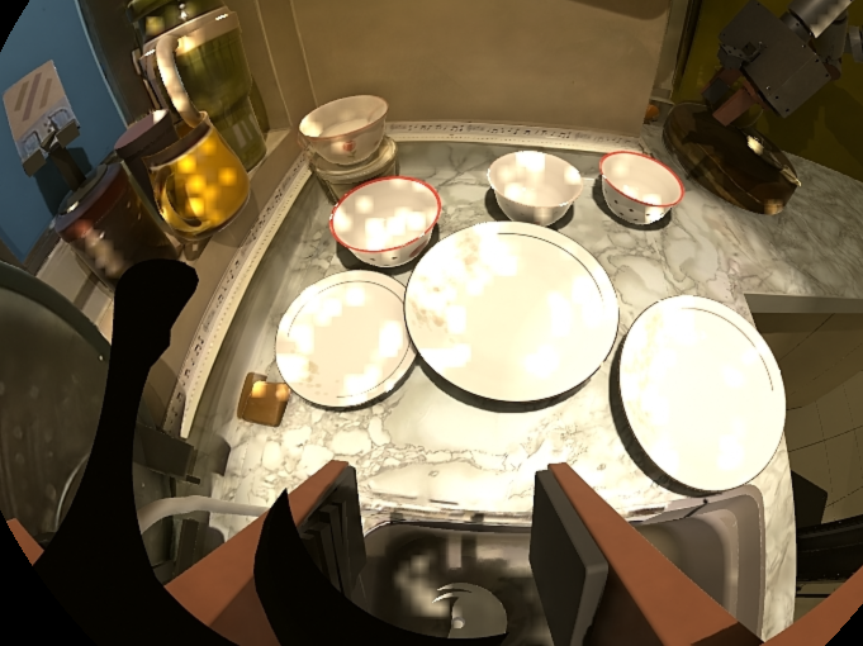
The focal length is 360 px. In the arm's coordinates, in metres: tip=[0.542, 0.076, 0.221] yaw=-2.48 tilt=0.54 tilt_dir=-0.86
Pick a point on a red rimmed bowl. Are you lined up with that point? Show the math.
Red rimmed bowl: pixel (392, 222)
Where the gripper would land: (466, 515)
Gap right in the picture ~ -0.087 m
Gap up in the picture ~ 0.312 m
Picture right, in the arm's axes = (cos(yaw), sin(yaw)) = (cos(-2.48), sin(-2.48)) = (-0.789, -0.614)
Picture up, in the arm's axes = (-sin(yaw), cos(yaw)) = (0.614, -0.789)
Move = gap right * picture right + gap up * picture up = -0.087 * (-0.789, -0.614) + 0.312 * (0.614, -0.789) = (0.260, -0.193) m
Goal = tip + move = (0.542, 0.076) + (0.260, -0.193) = (0.802, -0.117) m
Length of the move = sqrt(0.260**2 + (-0.193)**2) = 0.324 m
Lined up (within 0.02 m)? 0.324 >= 0.02, so no
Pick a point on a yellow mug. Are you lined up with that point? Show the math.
Yellow mug: pixel (190, 171)
Where the gripper would land: (466, 515)
Gap right in the picture ~ -0.219 m
Gap up in the picture ~ 0.207 m
Picture right, in the arm's axes = (cos(yaw), sin(yaw)) = (cos(-2.48), sin(-2.48)) = (-0.789, -0.614)
Picture up, in the arm's axes = (-sin(yaw), cos(yaw)) = (0.614, -0.789)
Move = gap right * picture right + gap up * picture up = -0.219 * (-0.789, -0.614) + 0.207 * (0.614, -0.789) = (0.300, -0.029) m
Goal = tip + move = (0.542, 0.076) + (0.300, -0.029) = (0.842, 0.047) m
Length of the move = sqrt(0.300**2 + (-0.029)**2) = 0.301 m
Lined up (within 0.02 m)? 0.301 >= 0.02, so no
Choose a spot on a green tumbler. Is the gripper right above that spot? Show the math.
Green tumbler: pixel (202, 60)
Where the gripper would land: (466, 515)
Gap right in the picture ~ -0.226 m
Gap up in the picture ~ 0.286 m
Picture right, in the arm's axes = (cos(yaw), sin(yaw)) = (cos(-2.48), sin(-2.48)) = (-0.789, -0.614)
Picture up, in the arm's axes = (-sin(yaw), cos(yaw)) = (0.614, -0.789)
Move = gap right * picture right + gap up * picture up = -0.226 * (-0.789, -0.614) + 0.286 * (0.614, -0.789) = (0.354, -0.087) m
Goal = tip + move = (0.542, 0.076) + (0.354, -0.087) = (0.896, -0.011) m
Length of the move = sqrt(0.354**2 + (-0.087)**2) = 0.365 m
Lined up (within 0.02 m)? 0.365 >= 0.02, so no
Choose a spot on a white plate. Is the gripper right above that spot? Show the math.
White plate: pixel (721, 381)
Where the gripper would land: (466, 515)
Gap right in the picture ~ 0.258 m
Gap up in the picture ~ 0.091 m
Picture right, in the arm's axes = (cos(yaw), sin(yaw)) = (cos(-2.48), sin(-2.48)) = (-0.789, -0.614)
Picture up, in the arm's axes = (-sin(yaw), cos(yaw)) = (0.614, -0.789)
Move = gap right * picture right + gap up * picture up = 0.258 * (-0.789, -0.614) + 0.091 * (0.614, -0.789) = (-0.148, -0.230) m
Goal = tip + move = (0.542, 0.076) + (-0.148, -0.230) = (0.394, -0.154) m
Length of the move = sqrt((-0.148)**2 + (-0.230)**2) = 0.274 m
Lined up (within 0.02 m)? 0.274 >= 0.02, so no
